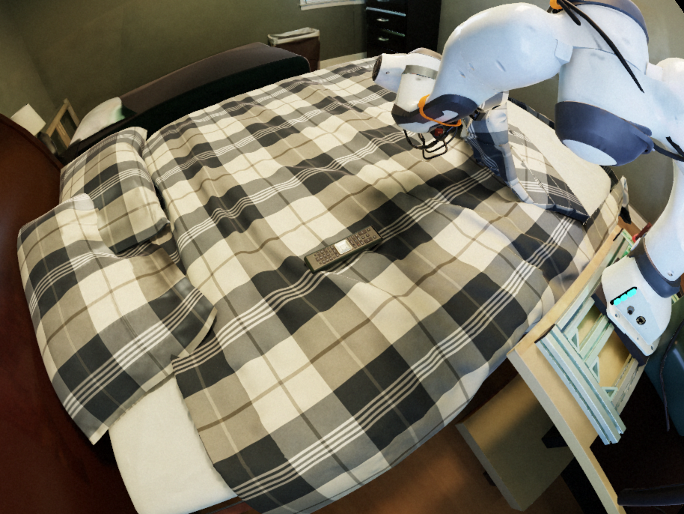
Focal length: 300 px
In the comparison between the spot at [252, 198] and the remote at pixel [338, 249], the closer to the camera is the remote at pixel [338, 249].
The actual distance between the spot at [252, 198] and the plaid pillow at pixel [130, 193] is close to 40.5 cm.
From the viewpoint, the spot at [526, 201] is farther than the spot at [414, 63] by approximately 26.3 cm.
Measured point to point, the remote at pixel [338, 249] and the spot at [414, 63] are 43.7 cm apart.
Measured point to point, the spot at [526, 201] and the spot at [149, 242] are 112.7 cm apart.
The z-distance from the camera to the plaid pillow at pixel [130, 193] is 74.7 cm.
